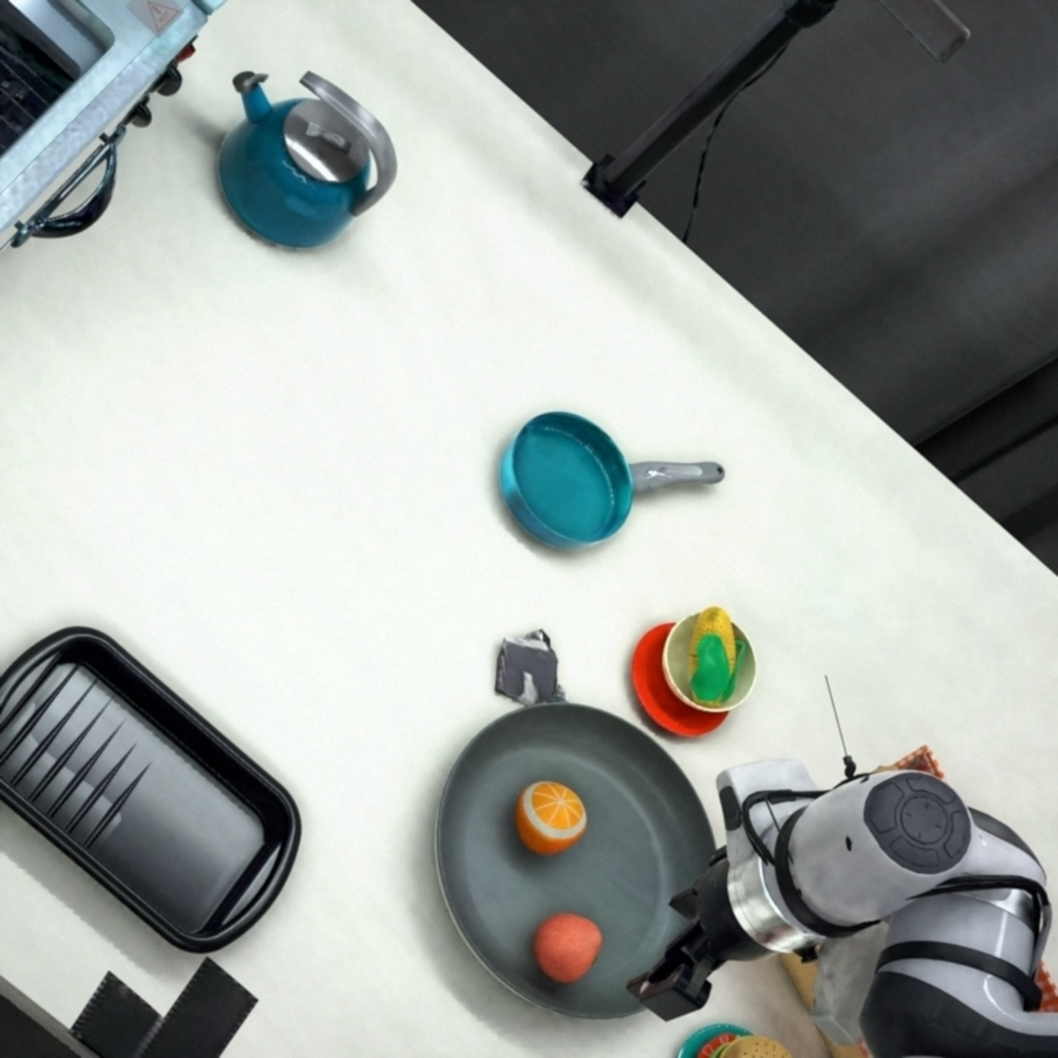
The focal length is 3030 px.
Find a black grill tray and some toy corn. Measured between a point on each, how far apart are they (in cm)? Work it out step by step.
Black grill tray: at (126, 772), depth ≈ 219.9 cm
Toy corn: at (713, 678), depth ≈ 242.7 cm
Difference in the image plane ≈ 44.3 cm
Depth difference = 242.7 - 219.9 = 22.8 cm
Total distance = √(difference in the image plane² + depth difference²) = √(44.3² + 22.8²) = 49.8 cm
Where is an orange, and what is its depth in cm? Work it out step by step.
Location: (555, 804)
Opposite edges: (551, 781), (551, 853)
Size in the image = 853 - 781 = 72 px
True size ≈ 5.6 cm
Distance from the camera = focal length × true size / size in the image = 3030 × 5.6 / 72 = 235.7 cm
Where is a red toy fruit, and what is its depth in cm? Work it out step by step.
Location: (567, 940)
Opposite edges: (542, 969), (590, 921)
Size in the image = √((590 - 542)² + (969 - 921)²) = 68 px
True size ≈ 5.1 cm
Distance from the camera = focal length × true size / size in the image = 3030 × 5.1 / 68 = 227.2 cm
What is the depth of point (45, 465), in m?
2.254
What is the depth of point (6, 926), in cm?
211.7
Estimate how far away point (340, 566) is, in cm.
234.9
